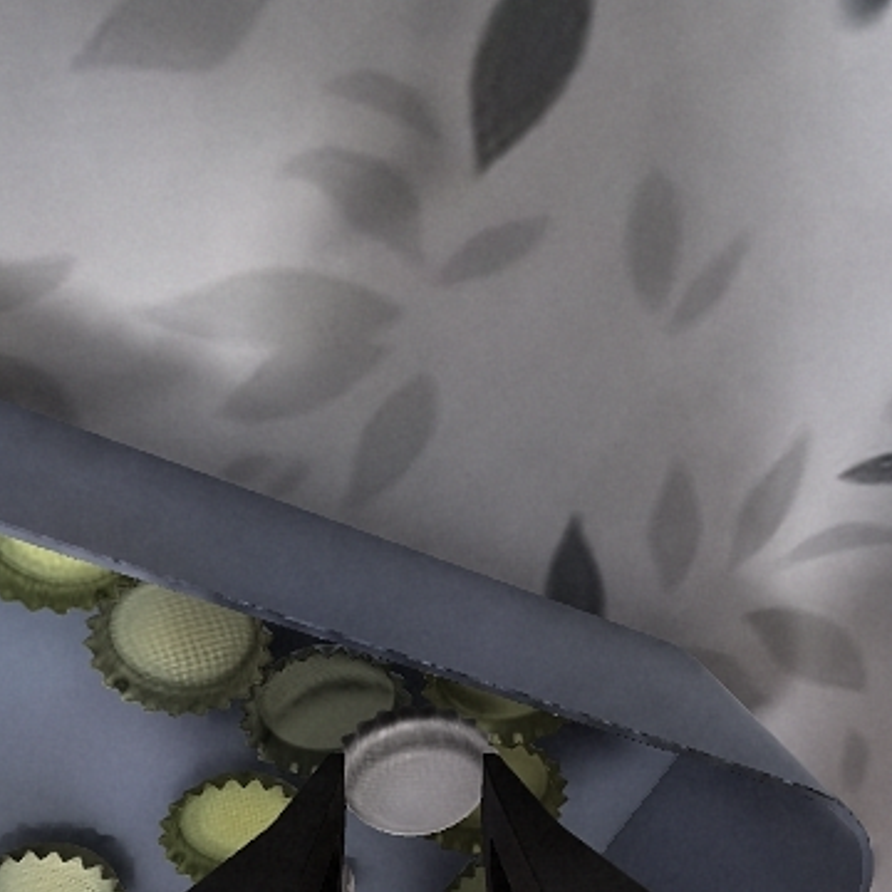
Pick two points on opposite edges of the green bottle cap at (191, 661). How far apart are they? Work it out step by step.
Actual size ≈ 3.0 cm
Opposite edges: (89, 627), (257, 683)
Size in the image = √((257 - 89)² + (683 - 627)²) = 177 px
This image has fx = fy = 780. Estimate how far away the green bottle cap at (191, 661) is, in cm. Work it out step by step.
Depth = focal length · actual size / size in the image = 780 · 3.0 / 177 = 13.2 cm
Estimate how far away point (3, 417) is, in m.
0.12
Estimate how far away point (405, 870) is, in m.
0.17
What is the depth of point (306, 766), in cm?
15.1
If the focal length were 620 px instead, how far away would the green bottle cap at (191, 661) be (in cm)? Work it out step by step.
Depth = focal length · actual size / size in the image = 620 · 3.0 / 177 = 10.5 cm
